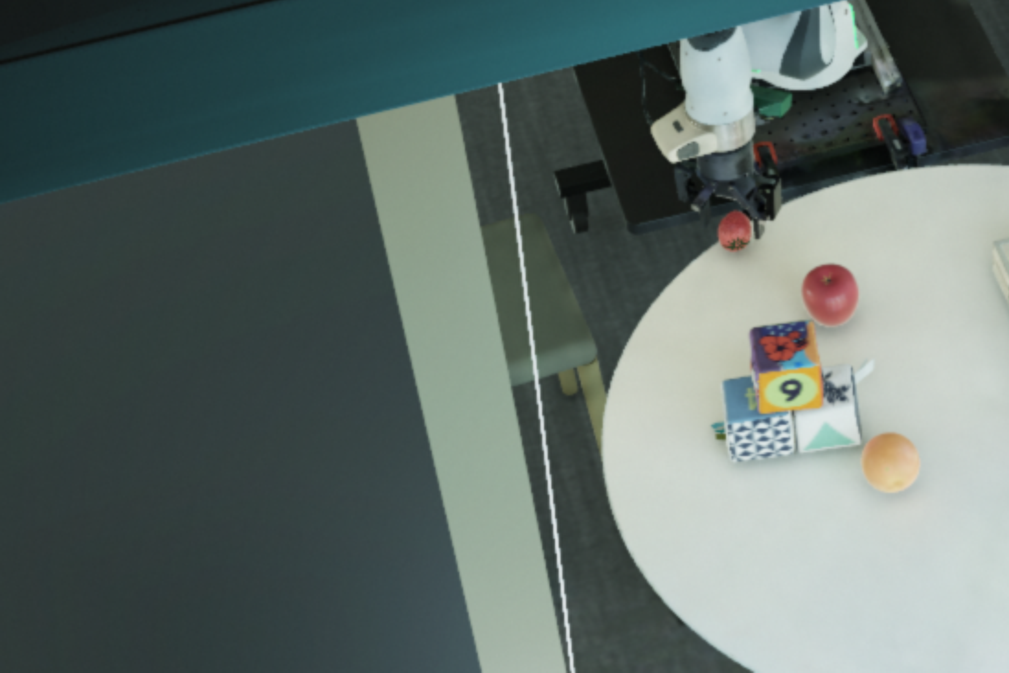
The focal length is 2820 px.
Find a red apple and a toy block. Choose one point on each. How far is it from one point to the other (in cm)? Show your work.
Red apple: at (824, 302), depth: about 360.4 cm
Toy block: at (750, 423), depth: about 344.8 cm
Gap in the image plane: about 17.0 cm
Depth gap = 360.4 - 344.8 = 15.6 cm
Straight-line distance = sqrt(gap in the image plane^2 + depth gap^2) = sqrt(17.0^2 + 15.6^2) = 23.1 cm
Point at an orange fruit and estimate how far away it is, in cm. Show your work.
Position in the image: (879, 466)
Edges: (877, 435), (903, 489)
Apparent size = sqrt((903 - 877)^2 + (489 - 435)^2) = 60 px
True size: about 7.1 cm
Distance from the camera = focal length * true size / apparent size = 2820 * 7.1 / 60 = 333.7 cm
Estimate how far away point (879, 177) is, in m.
3.855
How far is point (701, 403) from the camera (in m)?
3.578
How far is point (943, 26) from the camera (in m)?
4.181
